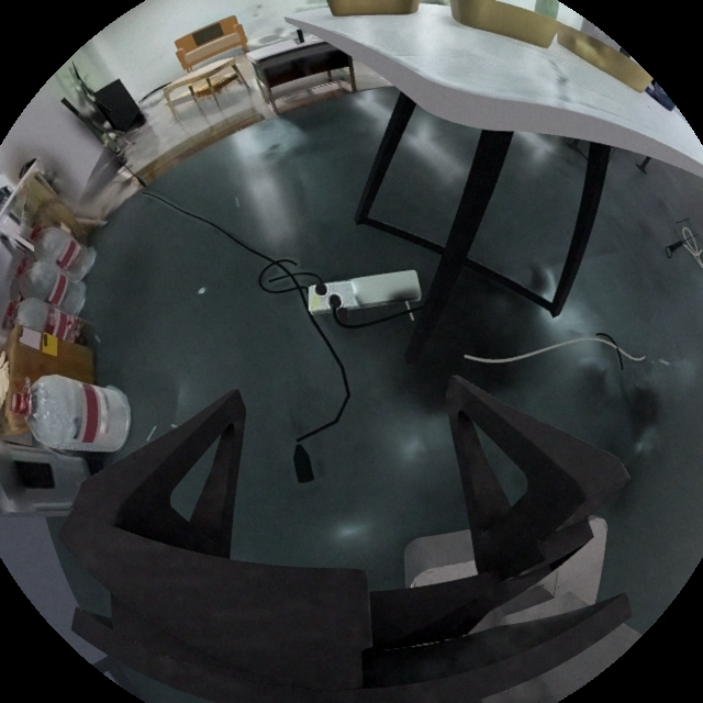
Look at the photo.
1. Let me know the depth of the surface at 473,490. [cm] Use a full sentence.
The surface at 473,490 lies at roughly 8.7cm from the camera.
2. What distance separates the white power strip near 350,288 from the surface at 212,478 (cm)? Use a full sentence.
The surface at 212,478 lies at a distance from the white power strip near 350,288 of about 78.5cm.
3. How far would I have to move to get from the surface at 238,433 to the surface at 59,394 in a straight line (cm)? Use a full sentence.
The distance from the surface at 238,433 to the surface at 59,394 is 95.5cm.
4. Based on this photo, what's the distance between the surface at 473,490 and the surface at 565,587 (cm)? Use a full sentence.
The vector from the surface at 473,490 to the surface at 565,587 has a length of 72.1cm.
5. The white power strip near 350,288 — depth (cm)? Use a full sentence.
In this image, the depth of the white power strip near 350,288 is roughly 83.7cm.
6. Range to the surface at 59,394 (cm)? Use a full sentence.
Judging by eye, the surface at 59,394 is 52.2cm from the camera.
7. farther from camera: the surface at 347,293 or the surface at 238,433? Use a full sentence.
Between the surface at 238,433 and the surface at 347,293, the one that lies farther from the camera is the surface at 347,293.
